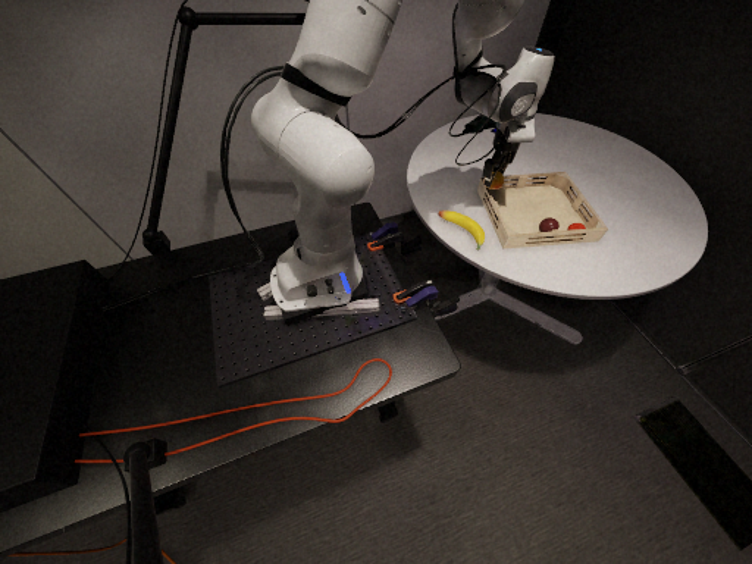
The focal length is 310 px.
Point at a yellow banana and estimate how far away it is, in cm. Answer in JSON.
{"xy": [478, 234], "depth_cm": 93.8}
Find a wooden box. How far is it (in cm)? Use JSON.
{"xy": [536, 201], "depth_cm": 106.0}
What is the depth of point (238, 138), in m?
1.360
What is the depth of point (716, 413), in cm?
136.9
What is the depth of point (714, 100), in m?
1.087
